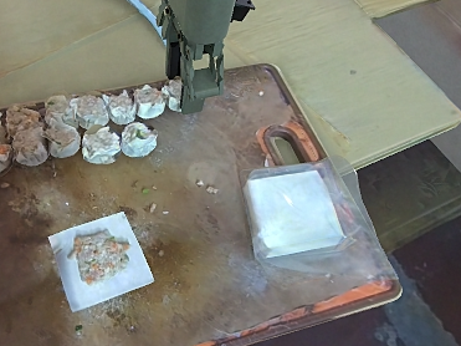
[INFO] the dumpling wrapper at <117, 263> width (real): 7.5 centimeters
